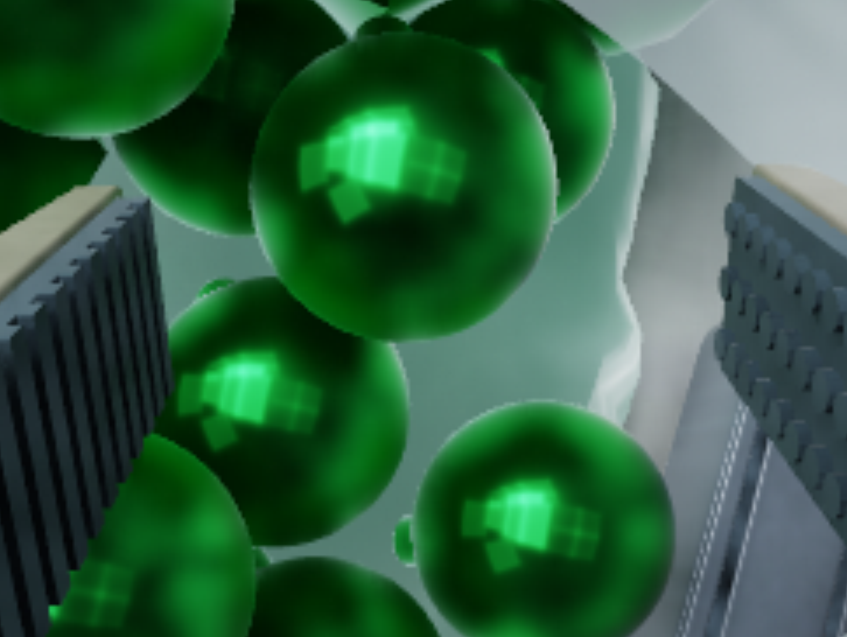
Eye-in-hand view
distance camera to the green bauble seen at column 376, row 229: 11.4 cm
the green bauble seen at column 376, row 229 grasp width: 3.7 cm
